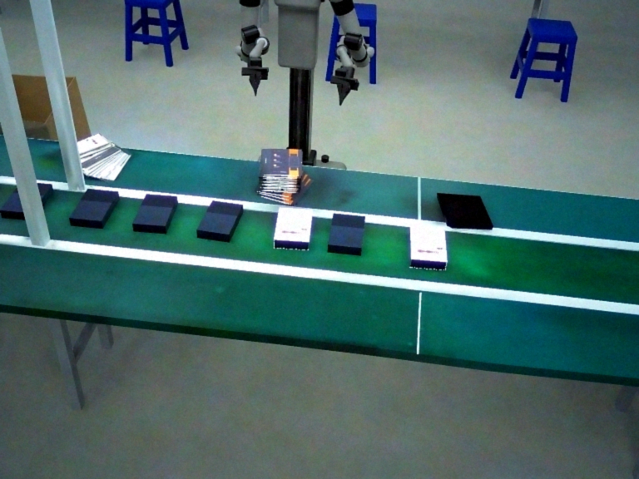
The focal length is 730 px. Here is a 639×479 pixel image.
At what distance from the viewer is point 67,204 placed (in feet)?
8.092

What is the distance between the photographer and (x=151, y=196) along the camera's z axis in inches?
97.16

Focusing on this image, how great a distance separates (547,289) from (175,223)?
1.195m

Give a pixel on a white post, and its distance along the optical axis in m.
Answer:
[56, 86], 2.287 m

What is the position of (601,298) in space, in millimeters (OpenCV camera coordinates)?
(843, 178, 2200)

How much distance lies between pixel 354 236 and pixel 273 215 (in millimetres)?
302

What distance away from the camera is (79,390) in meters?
2.711

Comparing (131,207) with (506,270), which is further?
(131,207)

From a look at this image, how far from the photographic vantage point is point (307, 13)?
3095 millimetres

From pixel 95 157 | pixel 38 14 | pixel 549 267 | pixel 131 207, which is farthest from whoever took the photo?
pixel 95 157

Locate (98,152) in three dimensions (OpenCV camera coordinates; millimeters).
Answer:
(-805, -317, 2679)

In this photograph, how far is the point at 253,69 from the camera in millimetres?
2794

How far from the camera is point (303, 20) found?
311.5 centimetres

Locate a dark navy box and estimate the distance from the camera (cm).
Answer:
[159,219], 237.0 cm

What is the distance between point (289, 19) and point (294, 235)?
122.1 centimetres

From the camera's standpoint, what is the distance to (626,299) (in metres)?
2.201

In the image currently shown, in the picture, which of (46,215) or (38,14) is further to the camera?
(46,215)

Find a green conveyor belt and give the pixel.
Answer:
(609, 269)

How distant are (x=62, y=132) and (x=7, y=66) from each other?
0.464 metres

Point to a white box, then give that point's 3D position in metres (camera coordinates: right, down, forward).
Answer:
(428, 249), at (0.339, 0.032, 2.295)

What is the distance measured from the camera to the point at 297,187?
2543 millimetres
